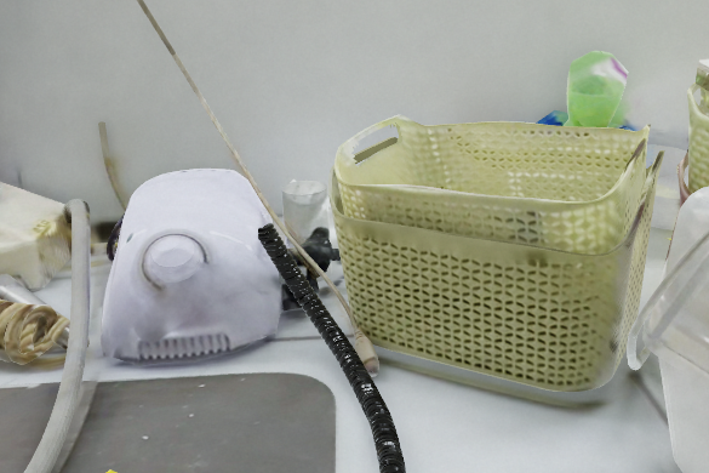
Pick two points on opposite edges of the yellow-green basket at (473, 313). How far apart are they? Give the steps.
Physical size ~ 15.6 cm
Opposite edges: (345, 283), (644, 270)
Size in the image = sqrt((644 - 345)**2 + (283 - 270)**2) = 299 px
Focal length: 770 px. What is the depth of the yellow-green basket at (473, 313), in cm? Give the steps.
Depth = focal length * physical size / size in the image = 770 * 15.6 / 299 = 40.2 cm
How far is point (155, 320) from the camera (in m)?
0.402
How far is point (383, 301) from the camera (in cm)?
40.7
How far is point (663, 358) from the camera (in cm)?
30.5
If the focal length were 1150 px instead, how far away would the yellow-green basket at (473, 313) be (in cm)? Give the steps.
Depth = focal length * physical size / size in the image = 1150 * 15.6 / 299 = 60.0 cm
